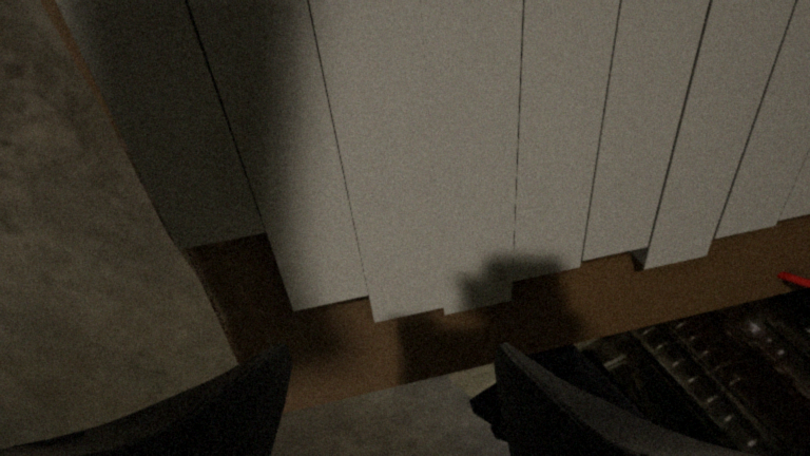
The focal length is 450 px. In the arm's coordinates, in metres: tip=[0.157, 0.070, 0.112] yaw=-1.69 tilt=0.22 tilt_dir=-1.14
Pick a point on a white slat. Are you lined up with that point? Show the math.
White slat: at (726, 67)
Where the gripper would land: (362, 190)
Error right in the picture ≈ 0.176 m
Error up in the picture ≈ 0.049 m
Picture right, in the arm's axes = (cos(yaw), sin(yaw)) = (cos(-1.69), sin(-1.69)) = (-0.119, -0.993)
Picture up, in the arm's axes = (-sin(yaw), cos(yaw)) = (0.993, -0.119)
Move = error right × picture right + error up × picture up = 0.176 × (-0.119, -0.993) + 0.049 × (0.993, -0.119) = (0.028, -0.181) m
Target = tip + move = (0.157, 0.070) + (0.028, -0.181) = (0.185, -0.111) m
Length of the move = √(0.028² + (-0.181)²) = 0.183 m
Lined up (within 0.02 m)? 0.183 ≥ 0.02, so no
